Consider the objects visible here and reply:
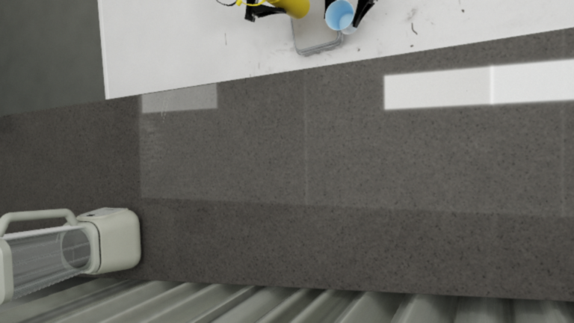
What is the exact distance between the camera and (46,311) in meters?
1.250

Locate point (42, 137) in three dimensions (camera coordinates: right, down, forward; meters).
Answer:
(-0.928, -0.090, 1.629)

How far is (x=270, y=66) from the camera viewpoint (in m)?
1.311

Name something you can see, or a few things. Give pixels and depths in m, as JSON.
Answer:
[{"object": "blender jug", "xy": [35, 262], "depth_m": 1.107}, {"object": "light blue cup", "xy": [341, 10], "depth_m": 1.114}]

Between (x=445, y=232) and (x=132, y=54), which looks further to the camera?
(x=132, y=54)

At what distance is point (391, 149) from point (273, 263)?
0.463 metres

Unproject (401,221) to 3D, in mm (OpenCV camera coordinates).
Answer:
(285, 149, 1064)

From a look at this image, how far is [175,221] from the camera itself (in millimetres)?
1370

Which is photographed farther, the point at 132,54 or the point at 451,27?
the point at 132,54

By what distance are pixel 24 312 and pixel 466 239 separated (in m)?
1.281

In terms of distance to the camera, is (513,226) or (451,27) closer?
(513,226)

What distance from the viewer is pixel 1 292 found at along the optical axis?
40.50 inches

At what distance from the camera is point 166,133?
1372 mm

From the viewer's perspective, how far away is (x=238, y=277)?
4.184 ft

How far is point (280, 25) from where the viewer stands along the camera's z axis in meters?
1.290

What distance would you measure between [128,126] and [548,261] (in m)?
1.261

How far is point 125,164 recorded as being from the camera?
4.769ft

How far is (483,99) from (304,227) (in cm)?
55.3
